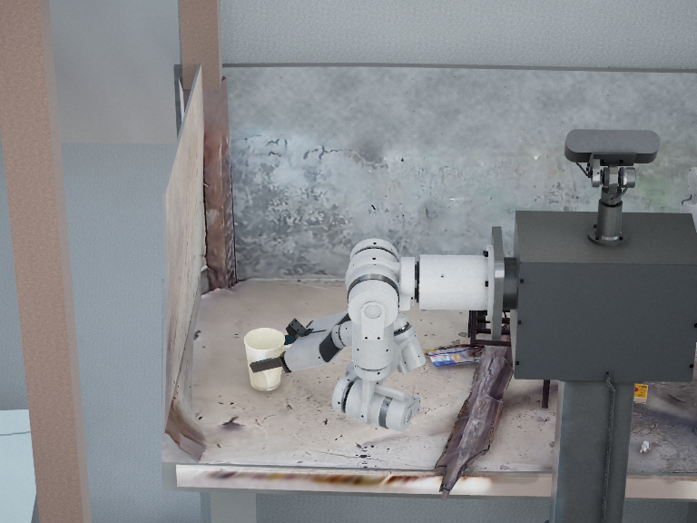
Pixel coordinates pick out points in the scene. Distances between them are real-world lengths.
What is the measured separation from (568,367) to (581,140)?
38.9 cm

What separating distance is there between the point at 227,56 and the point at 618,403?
1265mm

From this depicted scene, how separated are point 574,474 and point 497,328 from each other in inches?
13.71

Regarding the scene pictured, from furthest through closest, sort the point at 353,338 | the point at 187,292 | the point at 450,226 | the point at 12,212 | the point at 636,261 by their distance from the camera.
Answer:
the point at 450,226 > the point at 187,292 > the point at 353,338 > the point at 636,261 > the point at 12,212

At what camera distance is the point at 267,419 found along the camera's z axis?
3.971 m

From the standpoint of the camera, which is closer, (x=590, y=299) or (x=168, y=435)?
(x=590, y=299)

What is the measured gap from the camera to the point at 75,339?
3021 millimetres

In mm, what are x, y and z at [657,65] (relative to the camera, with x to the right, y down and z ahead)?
(655, -415, 4185)

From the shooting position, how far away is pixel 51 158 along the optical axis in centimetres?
279.3

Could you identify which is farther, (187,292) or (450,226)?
(450,226)

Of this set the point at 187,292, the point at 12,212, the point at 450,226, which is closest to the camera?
the point at 12,212

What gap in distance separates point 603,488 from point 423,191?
1030 millimetres

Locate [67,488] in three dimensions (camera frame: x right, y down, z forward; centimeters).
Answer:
(-44.0, 35.6, 309.1)

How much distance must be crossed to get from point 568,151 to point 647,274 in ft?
0.793

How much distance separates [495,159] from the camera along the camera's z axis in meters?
4.278

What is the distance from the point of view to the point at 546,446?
389.4 centimetres

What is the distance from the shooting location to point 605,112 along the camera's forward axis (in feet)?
13.805

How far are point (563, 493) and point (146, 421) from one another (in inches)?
85.95

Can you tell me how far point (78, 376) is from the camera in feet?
10.016

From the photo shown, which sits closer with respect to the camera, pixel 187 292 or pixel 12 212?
pixel 12 212

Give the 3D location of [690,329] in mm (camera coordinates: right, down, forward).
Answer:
(571, 113, 3300)

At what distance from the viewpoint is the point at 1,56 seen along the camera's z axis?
2714mm

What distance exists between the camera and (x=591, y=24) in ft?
13.584
